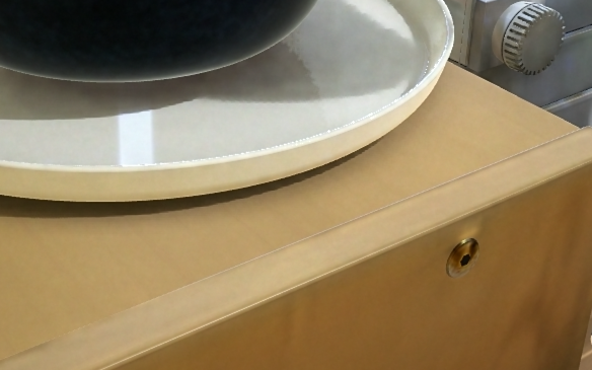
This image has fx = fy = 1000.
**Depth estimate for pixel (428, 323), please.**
The camera is 33.7 cm from pixel (428, 323).

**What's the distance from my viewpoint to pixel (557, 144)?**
36.3 cm or so.

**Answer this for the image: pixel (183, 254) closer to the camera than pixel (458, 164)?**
yes

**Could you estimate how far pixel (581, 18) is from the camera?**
It's 94.4 cm away.

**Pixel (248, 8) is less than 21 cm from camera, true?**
no

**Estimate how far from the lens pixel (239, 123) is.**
Close to 36.2 cm.

